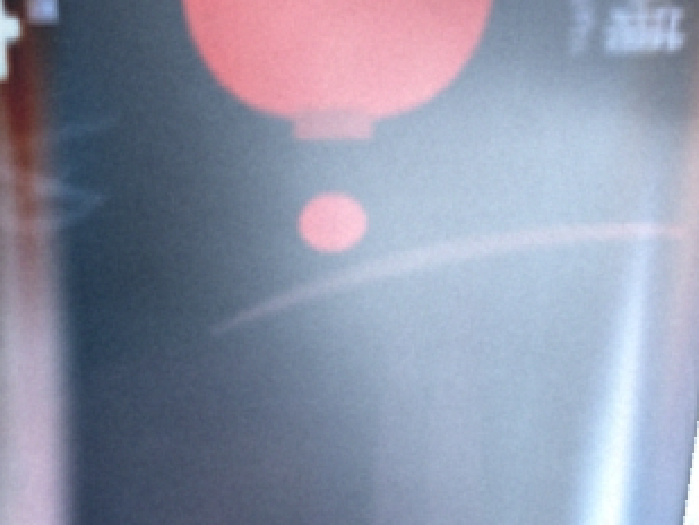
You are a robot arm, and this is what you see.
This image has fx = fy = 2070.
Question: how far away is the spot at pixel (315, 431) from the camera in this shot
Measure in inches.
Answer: 7 inches

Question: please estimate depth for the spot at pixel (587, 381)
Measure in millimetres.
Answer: 184 millimetres

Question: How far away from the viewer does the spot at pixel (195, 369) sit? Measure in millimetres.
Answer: 181 millimetres

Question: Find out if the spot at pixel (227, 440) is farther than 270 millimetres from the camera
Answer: no

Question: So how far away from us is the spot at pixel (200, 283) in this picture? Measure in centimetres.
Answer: 18 centimetres

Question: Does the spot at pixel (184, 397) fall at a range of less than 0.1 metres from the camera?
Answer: no

